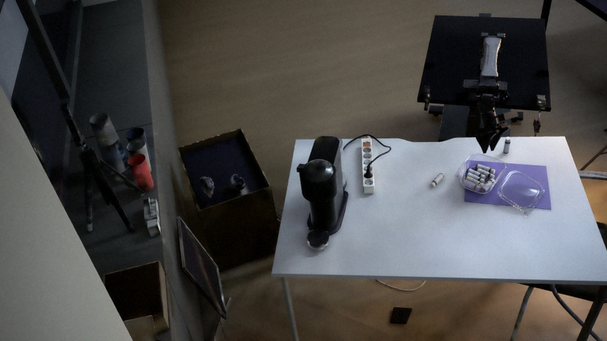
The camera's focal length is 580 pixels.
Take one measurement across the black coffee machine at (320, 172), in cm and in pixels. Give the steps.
Real size ≈ 37.9 cm
Edge pixels: (315, 139), (331, 234)
Size in the image = √((331 − 315)² + (234 − 139)²) = 96 px
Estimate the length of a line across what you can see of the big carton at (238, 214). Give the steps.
Real size ≈ 73.6 cm
Edge pixels: (213, 136), (254, 260)
Size in the image = √((254 − 213)² + (260 − 136)²) = 131 px
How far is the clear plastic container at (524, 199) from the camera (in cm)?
218.2
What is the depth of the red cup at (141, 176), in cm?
249.8
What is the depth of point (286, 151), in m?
3.87
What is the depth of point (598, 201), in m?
3.25
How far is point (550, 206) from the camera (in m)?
2.26
